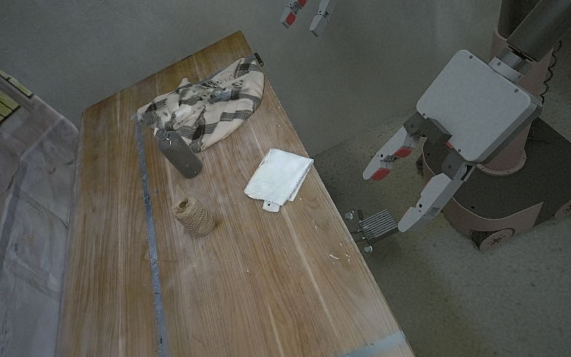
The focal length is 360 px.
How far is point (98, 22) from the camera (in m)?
1.286
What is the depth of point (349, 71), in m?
1.767
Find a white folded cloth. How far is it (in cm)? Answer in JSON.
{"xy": [282, 172], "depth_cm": 92.9}
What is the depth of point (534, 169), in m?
1.382
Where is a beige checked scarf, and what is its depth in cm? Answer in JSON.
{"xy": [180, 111], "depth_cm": 117.4}
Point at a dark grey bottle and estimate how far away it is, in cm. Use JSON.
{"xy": [170, 138], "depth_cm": 94.1}
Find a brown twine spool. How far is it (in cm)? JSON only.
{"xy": [195, 222], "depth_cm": 85.5}
